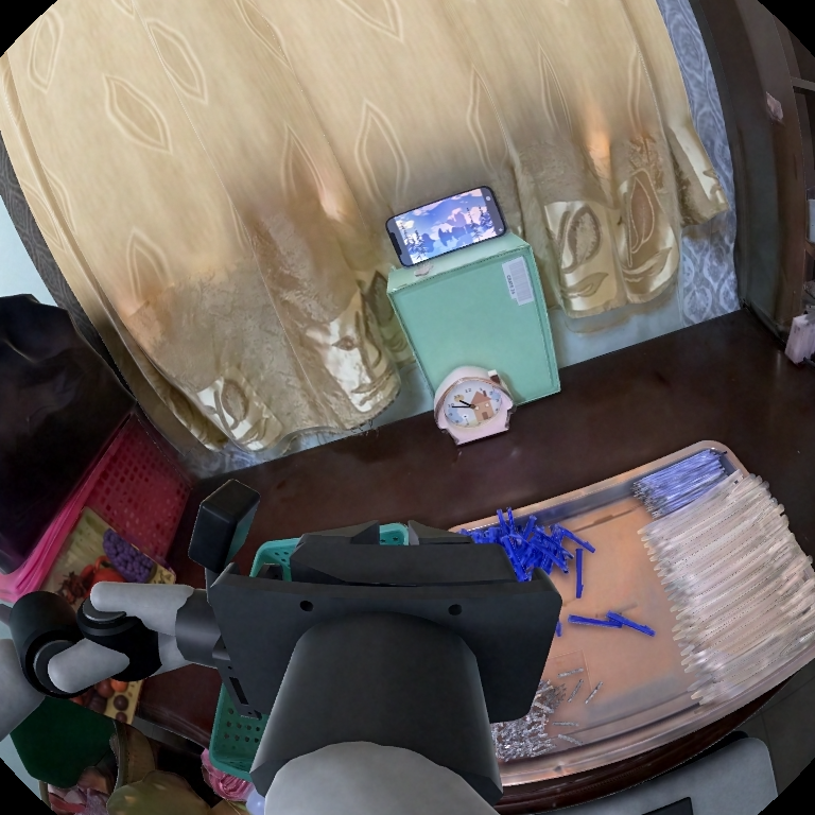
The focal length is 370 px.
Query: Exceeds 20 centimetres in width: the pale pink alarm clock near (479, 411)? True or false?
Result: False
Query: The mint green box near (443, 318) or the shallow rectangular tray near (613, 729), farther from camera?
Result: The mint green box is further away.
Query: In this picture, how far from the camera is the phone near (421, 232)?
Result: 48.7 centimetres.
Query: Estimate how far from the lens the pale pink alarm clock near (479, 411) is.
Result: Around 52.9 centimetres.
